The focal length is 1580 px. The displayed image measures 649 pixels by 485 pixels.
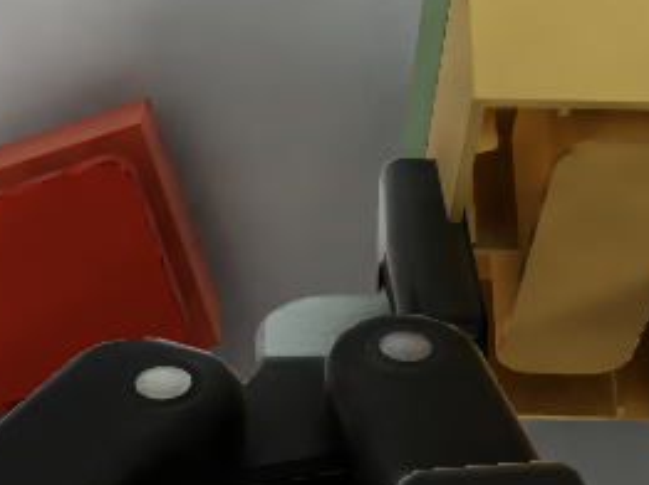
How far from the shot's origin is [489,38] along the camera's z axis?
0.438 ft

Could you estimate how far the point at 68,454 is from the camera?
0.107 m

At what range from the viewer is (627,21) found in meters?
0.135

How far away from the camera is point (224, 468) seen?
114 millimetres

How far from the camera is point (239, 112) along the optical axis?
0.724ft

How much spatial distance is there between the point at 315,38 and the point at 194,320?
43 millimetres

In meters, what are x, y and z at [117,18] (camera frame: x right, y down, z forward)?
(-0.029, -0.031, 0.216)

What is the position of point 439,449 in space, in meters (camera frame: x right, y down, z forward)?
(0.008, 0.014, 0.109)

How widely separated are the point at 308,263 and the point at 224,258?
12 mm

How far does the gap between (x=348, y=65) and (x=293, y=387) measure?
10.1cm

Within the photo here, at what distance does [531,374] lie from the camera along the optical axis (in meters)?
0.187

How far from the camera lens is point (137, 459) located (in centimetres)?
10.7

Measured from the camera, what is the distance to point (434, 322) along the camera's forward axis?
4.89 inches

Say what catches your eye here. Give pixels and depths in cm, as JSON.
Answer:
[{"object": "yellow toy brick", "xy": [635, 68], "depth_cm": 13.2}]
